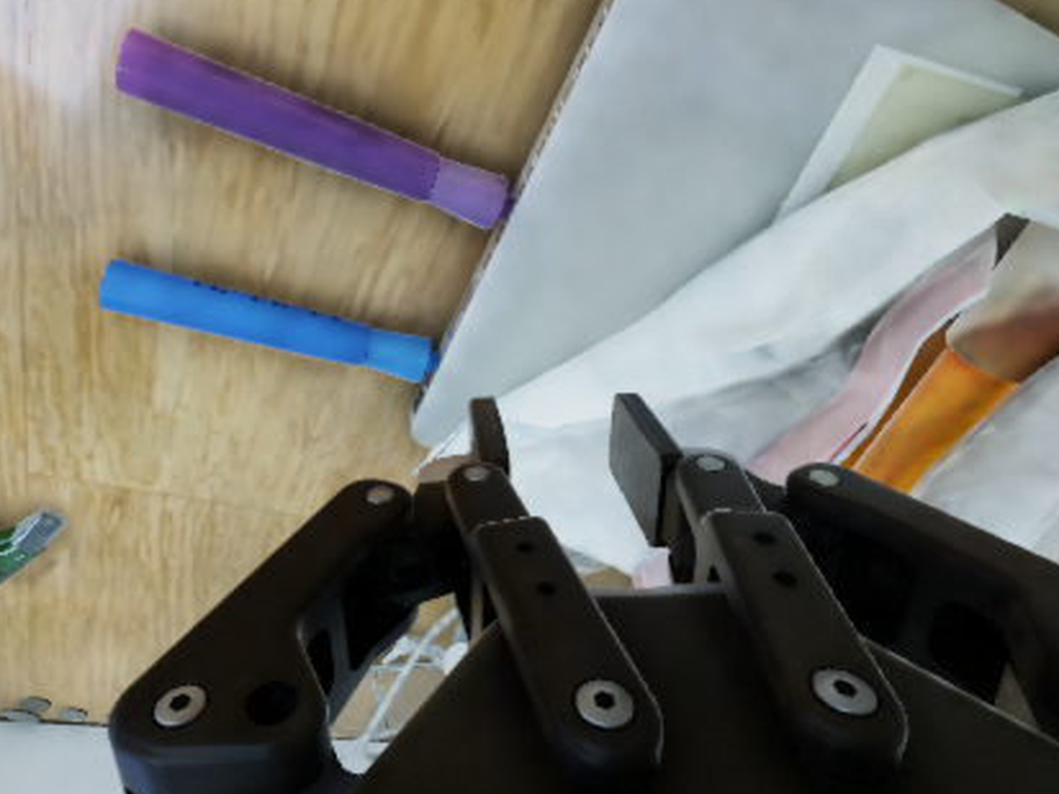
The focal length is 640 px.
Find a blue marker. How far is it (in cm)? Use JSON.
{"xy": [255, 325], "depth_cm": 22.8}
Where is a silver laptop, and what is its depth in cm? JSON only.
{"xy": [674, 104], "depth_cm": 19.1}
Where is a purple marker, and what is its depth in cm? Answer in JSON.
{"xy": [258, 116], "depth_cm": 18.3}
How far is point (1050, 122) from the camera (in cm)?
19.3
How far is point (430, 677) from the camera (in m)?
0.444
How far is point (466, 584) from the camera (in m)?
0.120
